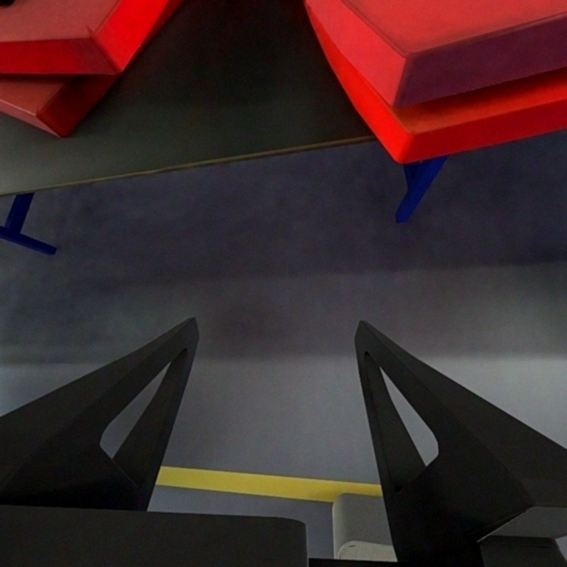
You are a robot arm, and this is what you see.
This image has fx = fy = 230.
How far left or right of the fingertips is point (36, 145)? Round it. Tell me briefly.

About 8in to the left.

How far left or right should I steer the arm to line up with point (102, 71)? Round it. Tell me briefly.

About 5in to the left.

Measured only along the gripper's pointing direction, how far away from the fingertips is point (36, 145)? Round it. Tell me briefly.

Point (36, 145) is 5in ahead.

Should the jaws be shifted right to match up with point (238, 38)? Write 1 for yes and 0 for no.

0

What's the remaining forward stroke to point (238, 38)? Round it. Tell me briefly.

Point (238, 38): 7in.

How far forward is point (102, 71), measured from the fingertips along where the gripper points? Round it. Tell me briefly.

Close to 5in.

